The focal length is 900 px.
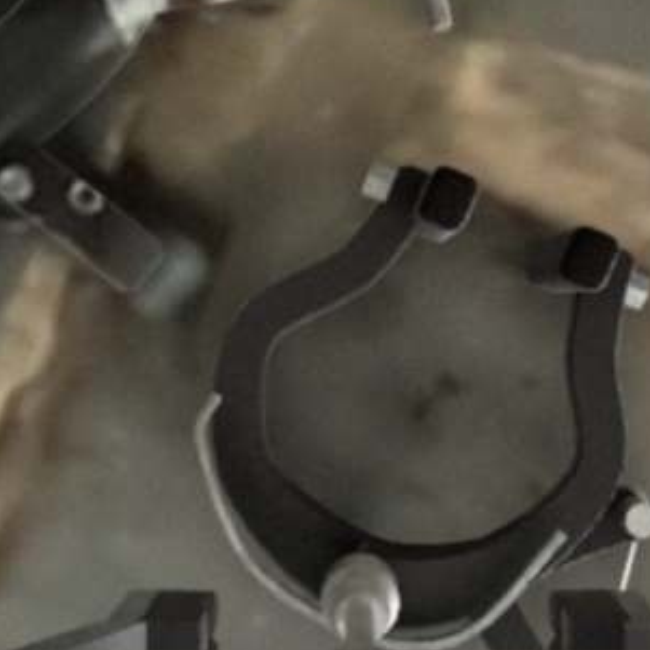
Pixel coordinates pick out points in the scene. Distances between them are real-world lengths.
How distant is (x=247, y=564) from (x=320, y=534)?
2.0 cm

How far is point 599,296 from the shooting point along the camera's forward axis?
0.659 ft

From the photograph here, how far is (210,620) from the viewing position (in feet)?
0.497

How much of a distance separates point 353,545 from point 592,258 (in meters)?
0.086

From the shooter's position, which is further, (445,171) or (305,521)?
(305,521)

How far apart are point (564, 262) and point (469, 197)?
0.081 feet

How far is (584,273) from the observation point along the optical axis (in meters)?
0.188

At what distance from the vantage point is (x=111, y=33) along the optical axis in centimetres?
20.7

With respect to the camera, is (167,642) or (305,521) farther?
(305,521)

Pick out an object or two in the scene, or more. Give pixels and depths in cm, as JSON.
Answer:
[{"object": "black horseshoe-shaped clamp", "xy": [581, 512], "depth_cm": 20.2}]

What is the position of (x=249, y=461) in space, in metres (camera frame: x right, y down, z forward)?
(-0.017, 0.031, 0.212)

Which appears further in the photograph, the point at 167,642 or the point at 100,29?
the point at 100,29

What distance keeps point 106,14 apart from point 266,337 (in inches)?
3.25

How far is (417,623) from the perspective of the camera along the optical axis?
8.04 inches

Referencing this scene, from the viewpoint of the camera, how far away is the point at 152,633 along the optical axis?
141mm

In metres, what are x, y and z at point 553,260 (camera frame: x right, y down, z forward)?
(0.051, -0.014, 0.198)

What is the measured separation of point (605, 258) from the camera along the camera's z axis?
188mm

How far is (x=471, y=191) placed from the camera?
0.621 ft
